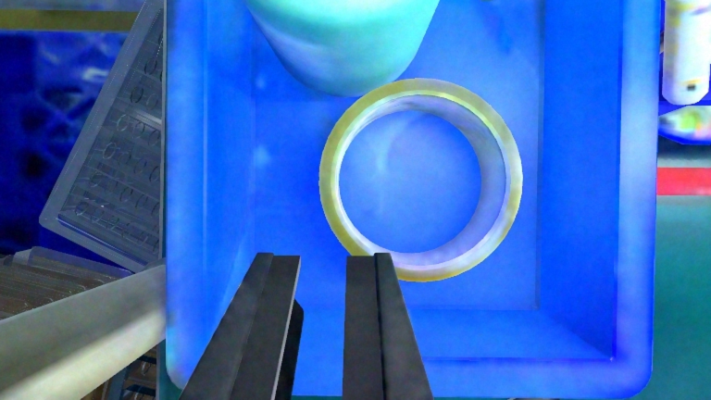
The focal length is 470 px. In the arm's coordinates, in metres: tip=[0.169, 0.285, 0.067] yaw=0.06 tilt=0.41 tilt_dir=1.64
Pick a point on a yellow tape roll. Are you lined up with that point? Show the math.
Yellow tape roll: at (485, 227)
Going straight down, the gripper lands at: (339, 244)
Offset right in the image ≈ 0.069 m
Offset up in the image ≈ 0.012 m
Image right, in the arm's axes = (cos(yaw), sin(yaw)) = (cos(0.06), sin(0.06)) = (0.998, 0.060)
Image up, in the arm's axes = (-sin(yaw), cos(yaw)) = (-0.060, 0.998)
Move = offset right · image right + offset up · image up = 0.069 · (0.998, 0.060) + 0.012 · (-0.060, 0.998) = (0.068, 0.016) m
Target = tip + move = (0.169, 0.285) + (0.068, 0.016) = (0.237, 0.301) m
Distance to move = √(0.068² + 0.016²) = 0.070 m
Lined up (within 0.02 m)? 0.070 ≥ 0.02, so no
